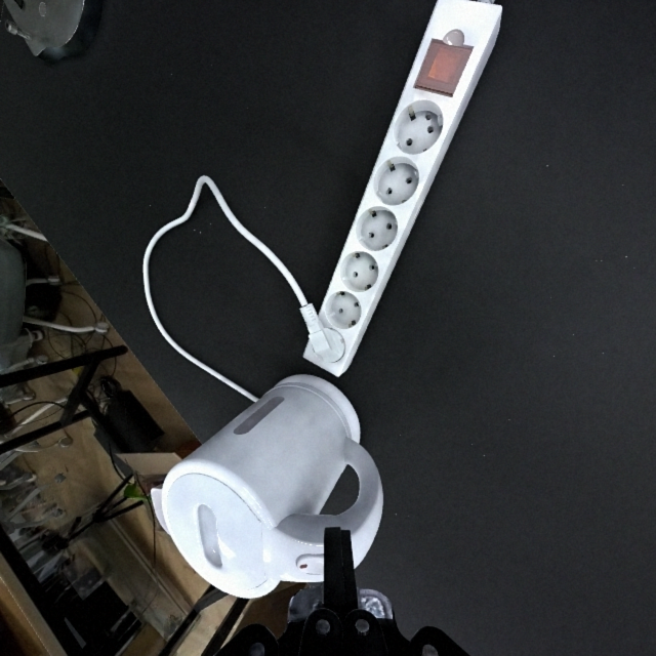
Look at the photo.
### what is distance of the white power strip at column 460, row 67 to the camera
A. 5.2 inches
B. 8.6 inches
B

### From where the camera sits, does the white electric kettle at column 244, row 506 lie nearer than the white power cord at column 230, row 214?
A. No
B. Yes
B

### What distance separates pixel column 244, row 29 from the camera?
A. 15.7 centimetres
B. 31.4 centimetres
B

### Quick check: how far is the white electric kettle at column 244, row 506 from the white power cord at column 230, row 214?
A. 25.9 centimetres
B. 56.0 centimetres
A

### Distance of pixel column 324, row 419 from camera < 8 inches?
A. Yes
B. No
B

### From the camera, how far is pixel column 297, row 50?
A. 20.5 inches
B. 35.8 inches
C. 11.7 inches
C

